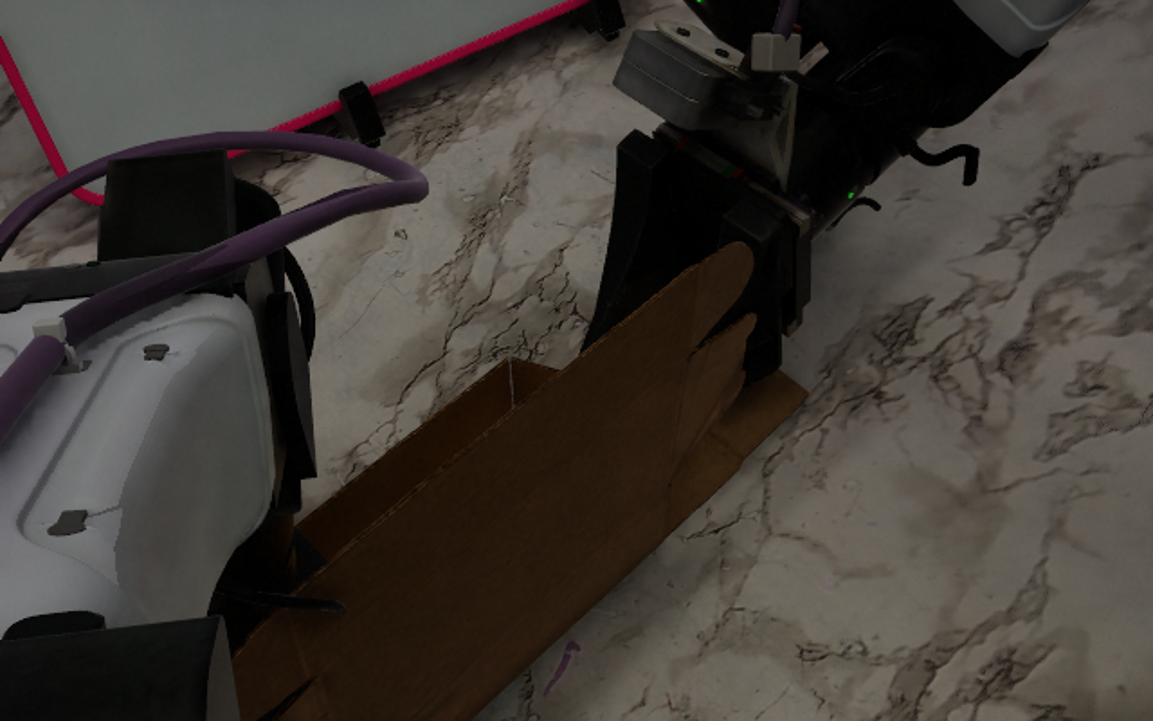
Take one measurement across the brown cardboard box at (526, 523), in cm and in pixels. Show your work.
Physical size ≈ 10.5 cm
Edges: (437, 413), (594, 607)
Size in pixels = sqrt((594 - 437)^2 + (607 - 413)^2) = 250 px
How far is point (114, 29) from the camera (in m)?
0.731
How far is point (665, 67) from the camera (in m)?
0.567
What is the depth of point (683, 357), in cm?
53.8
